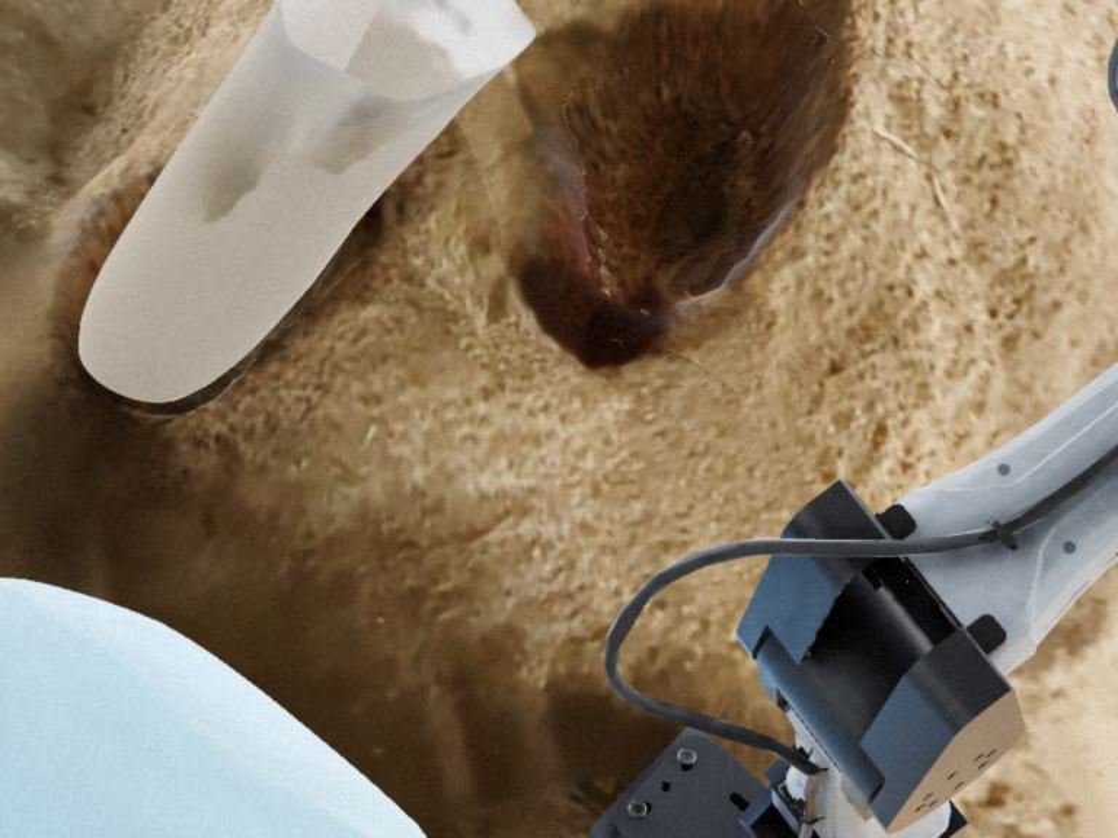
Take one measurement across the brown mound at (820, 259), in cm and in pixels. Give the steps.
Physical size: about 8.5 cm
Endpoints: (764, 325), (859, 215)
Size in the image = sqrt((859 - 764)^2 + (325 - 215)^2) = 145 px
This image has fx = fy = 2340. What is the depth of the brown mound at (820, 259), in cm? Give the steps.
Depth = focal length * physical size / size in the image = 2340 * 8.5 / 145 = 137.2 cm
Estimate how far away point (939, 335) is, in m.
1.369
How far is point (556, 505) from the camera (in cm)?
133.7
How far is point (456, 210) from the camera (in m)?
1.334
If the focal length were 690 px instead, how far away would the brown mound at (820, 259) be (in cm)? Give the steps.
Depth = focal length * physical size / size in the image = 690 * 8.5 / 145 = 40.4 cm
